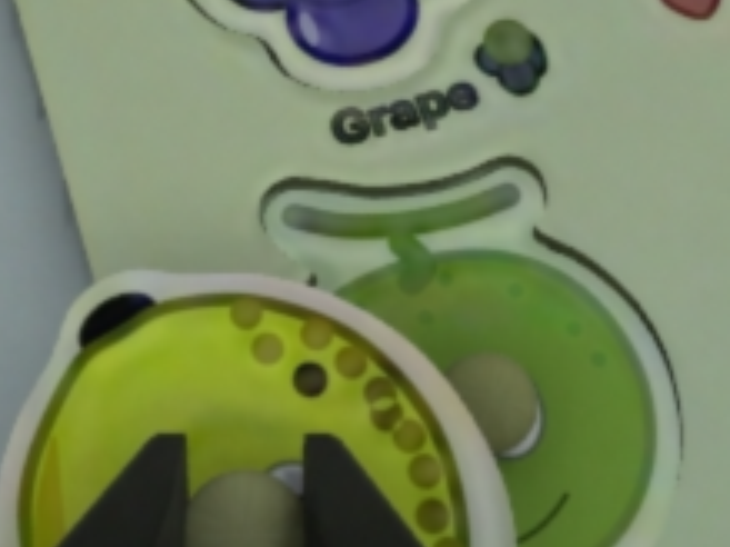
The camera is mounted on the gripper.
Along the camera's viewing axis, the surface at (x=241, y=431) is 11.9 centimeters out.
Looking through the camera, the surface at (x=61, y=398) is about 11.8 centimeters away.
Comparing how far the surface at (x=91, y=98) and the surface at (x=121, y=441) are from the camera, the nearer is the surface at (x=121, y=441).
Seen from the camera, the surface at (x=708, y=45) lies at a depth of 16.8 centimeters.
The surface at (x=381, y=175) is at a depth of 15.9 centimeters.
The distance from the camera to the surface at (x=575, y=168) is 16.2 centimeters.
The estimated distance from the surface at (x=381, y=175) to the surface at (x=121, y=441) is 5.7 centimeters.
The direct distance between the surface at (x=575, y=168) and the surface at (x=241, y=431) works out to 6.6 centimeters.
